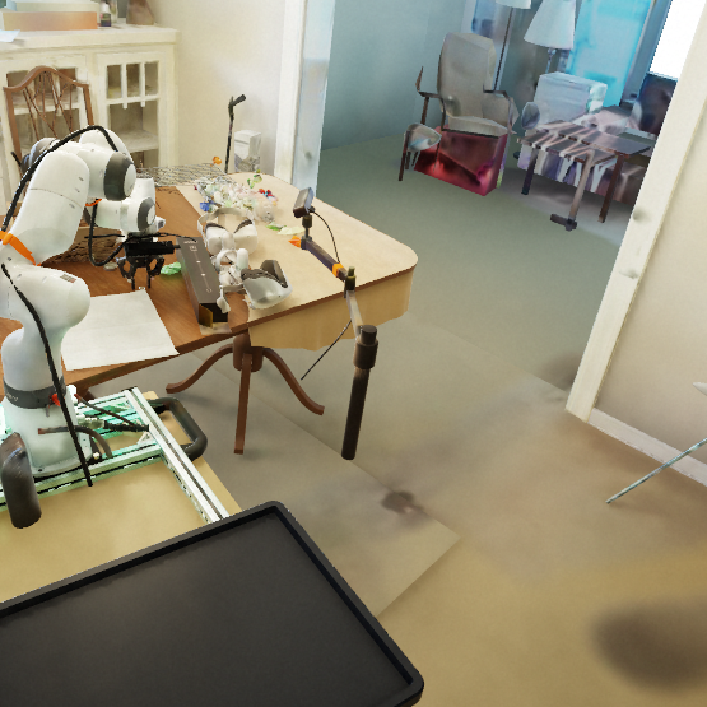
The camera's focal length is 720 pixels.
> Check which of the white vr headset at pixel (268, 285) and the spot at (49, 652) is farther from the camera.
The white vr headset at pixel (268, 285)
> Could you work out the distance between the white vr headset at pixel (268, 285) and the side chair at pixel (17, 148)? Round it.
~2.3m
> need distance the spot at (395, 534) to the spot at (288, 475)
Round it.
~0.5m
> please estimate depth for the side chair at pixel (17, 148)
Round it.
~3.6m
> Say how far the spot at (117, 192) is from the spot at (415, 684). Round it.
~1.1m
> Work out how far the spot at (415, 684) is from the camera's viewpoint. Round it.
~1.0m
